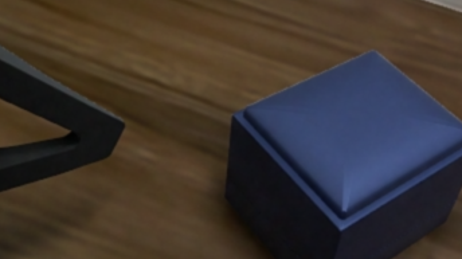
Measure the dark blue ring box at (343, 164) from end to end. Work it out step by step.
Real size ≈ 8.1 cm
Opposite edges: (251, 228), (436, 101)
Size in pixels = sqrt((436 - 251)^2 + (228 - 101)^2) = 224 px
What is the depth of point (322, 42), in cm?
34.2
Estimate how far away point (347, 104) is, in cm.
23.0
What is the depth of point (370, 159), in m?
0.213
